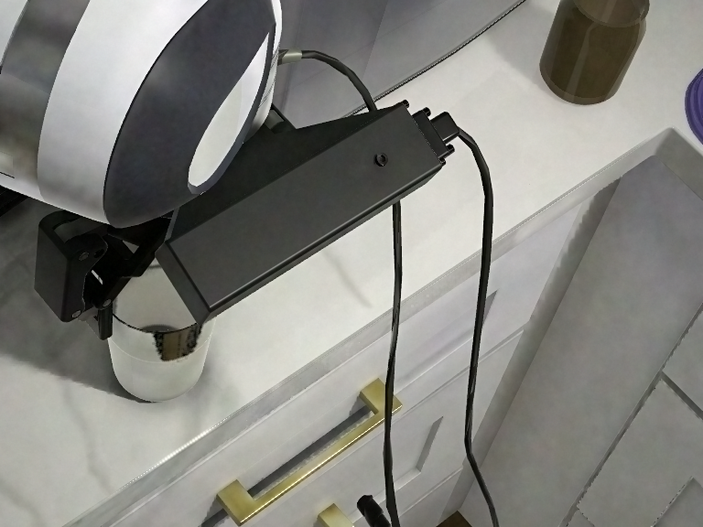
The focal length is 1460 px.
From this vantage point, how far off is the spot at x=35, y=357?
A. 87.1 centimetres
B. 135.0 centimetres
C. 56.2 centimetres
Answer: A
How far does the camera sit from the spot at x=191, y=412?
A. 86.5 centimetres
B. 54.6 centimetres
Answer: A
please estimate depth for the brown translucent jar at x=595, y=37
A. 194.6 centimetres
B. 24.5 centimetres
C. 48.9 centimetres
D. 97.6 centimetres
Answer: D
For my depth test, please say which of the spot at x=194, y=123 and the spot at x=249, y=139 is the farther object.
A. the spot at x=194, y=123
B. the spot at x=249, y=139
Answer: B
